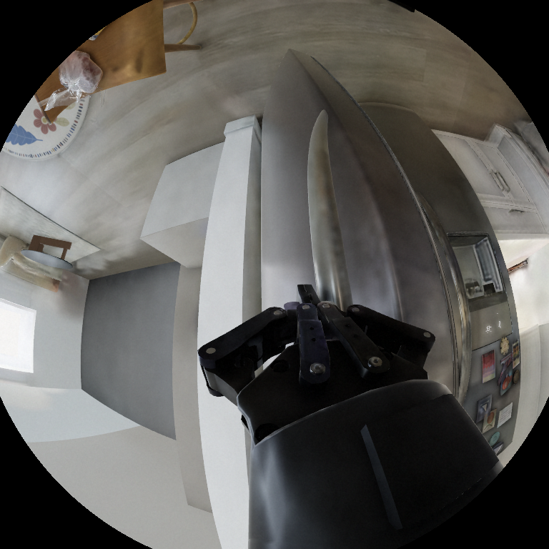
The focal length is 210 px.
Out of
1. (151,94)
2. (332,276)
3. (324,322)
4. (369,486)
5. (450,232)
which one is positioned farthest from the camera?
(151,94)

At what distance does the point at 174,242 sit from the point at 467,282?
1.432 m

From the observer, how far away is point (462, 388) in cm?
33.2

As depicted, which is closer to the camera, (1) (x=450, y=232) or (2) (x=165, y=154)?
(1) (x=450, y=232)

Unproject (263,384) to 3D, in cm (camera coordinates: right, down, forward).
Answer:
(-0.4, 4.2, 7.2)

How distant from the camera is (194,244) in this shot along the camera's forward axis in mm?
1166

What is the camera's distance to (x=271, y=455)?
36 mm

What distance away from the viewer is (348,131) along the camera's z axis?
0.766 feet

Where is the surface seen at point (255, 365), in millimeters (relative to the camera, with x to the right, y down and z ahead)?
(-10, 49, 105)

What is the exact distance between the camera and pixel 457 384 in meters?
0.143

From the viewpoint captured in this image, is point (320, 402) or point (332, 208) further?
point (332, 208)

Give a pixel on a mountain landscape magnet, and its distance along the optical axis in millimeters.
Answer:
(487, 359), 337 millimeters

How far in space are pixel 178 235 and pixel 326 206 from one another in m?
1.065

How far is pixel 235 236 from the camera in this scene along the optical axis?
2.306 feet

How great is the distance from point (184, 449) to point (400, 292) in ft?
5.649

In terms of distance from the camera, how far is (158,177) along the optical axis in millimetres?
1367

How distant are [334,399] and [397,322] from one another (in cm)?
6.8

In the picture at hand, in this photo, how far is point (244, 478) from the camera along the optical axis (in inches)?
16.57
